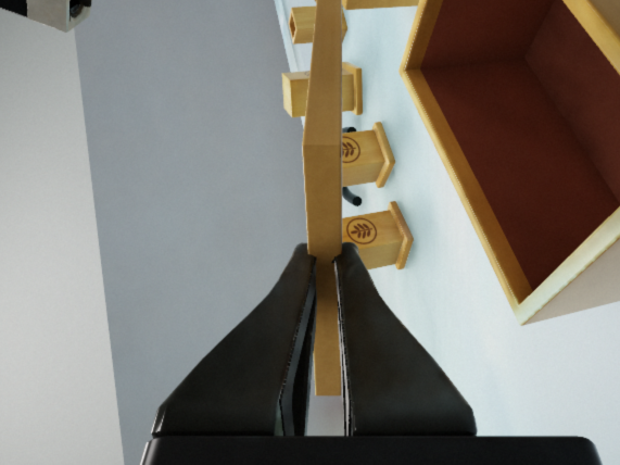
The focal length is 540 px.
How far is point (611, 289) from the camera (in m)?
0.227
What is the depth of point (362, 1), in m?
0.387
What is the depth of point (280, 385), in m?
0.091
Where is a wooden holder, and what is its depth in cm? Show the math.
Position in the image: (357, 77)
Edge pixels: (351, 63), (361, 114)
Apparent size = sqrt((361 - 351)^2 + (114 - 63)^2) = 52 px
True size ≈ 6.1 cm
Distance from the camera = focal length * true size / apparent size = 540 * 6.1 / 52 = 63.3 cm
